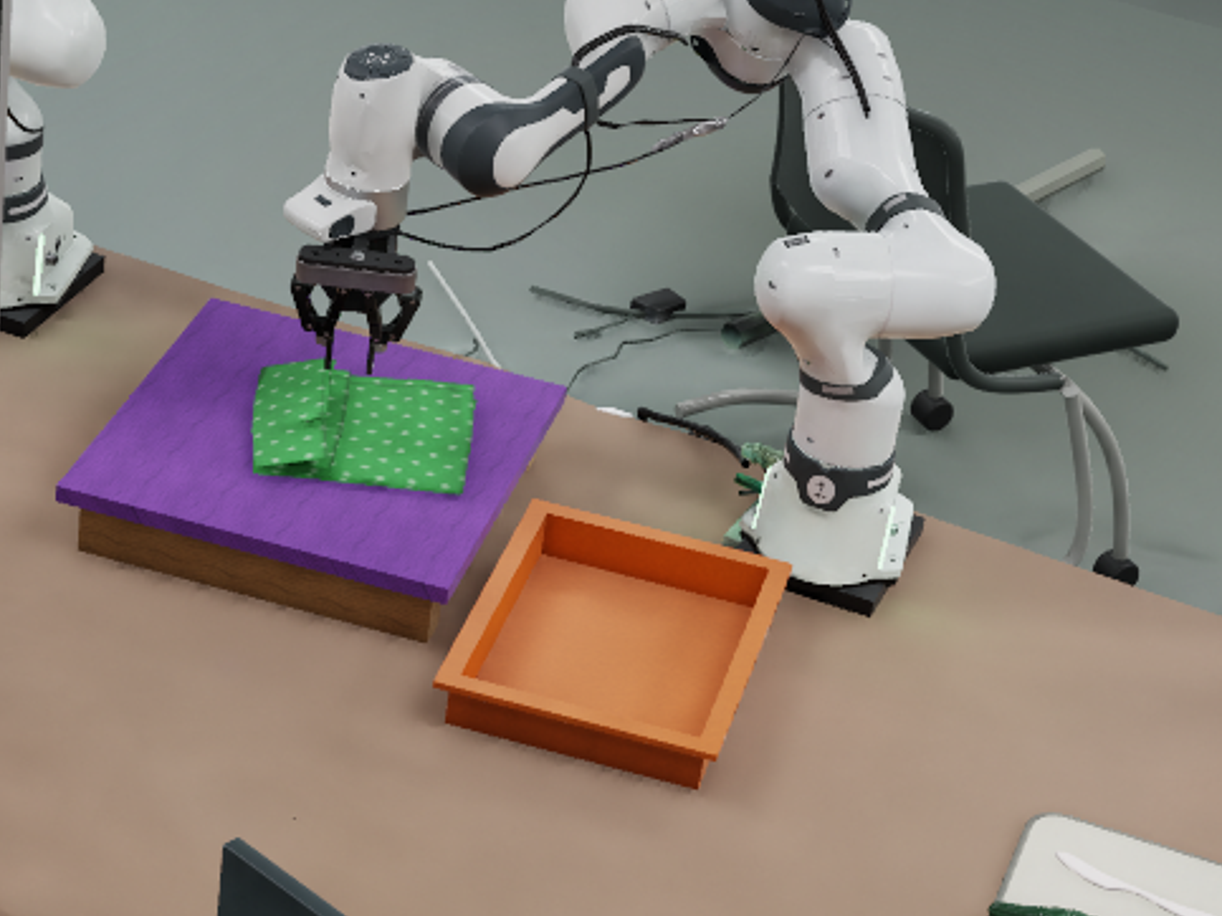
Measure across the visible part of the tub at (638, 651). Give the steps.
Actual size ≈ 29.5 cm
Edge pixels: (473, 605), (748, 678)
Size in the image = sqrt((748 - 473)^2 + (678 - 605)^2) = 285 px
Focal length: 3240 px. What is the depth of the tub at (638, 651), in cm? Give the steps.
Distance from the camera = focal length * actual size / size in the image = 3240 * 29.5 / 285 = 335.4 cm
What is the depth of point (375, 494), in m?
3.46
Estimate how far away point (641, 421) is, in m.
3.83
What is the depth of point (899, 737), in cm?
335.2
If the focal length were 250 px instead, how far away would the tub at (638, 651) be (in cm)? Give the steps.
Distance from the camera = focal length * actual size / size in the image = 250 * 29.5 / 285 = 25.9 cm
